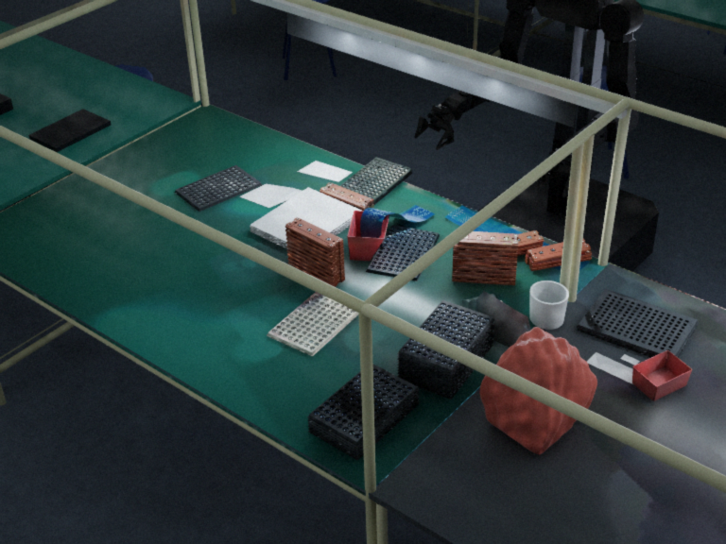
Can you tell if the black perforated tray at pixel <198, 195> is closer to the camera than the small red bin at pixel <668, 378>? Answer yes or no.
No.

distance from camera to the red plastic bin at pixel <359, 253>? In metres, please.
3.42

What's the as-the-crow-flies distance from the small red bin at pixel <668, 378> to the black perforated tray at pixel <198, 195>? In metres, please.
1.72

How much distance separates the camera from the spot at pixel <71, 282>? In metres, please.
3.38

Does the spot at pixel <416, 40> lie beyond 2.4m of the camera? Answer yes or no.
Yes.

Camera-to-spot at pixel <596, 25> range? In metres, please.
3.83

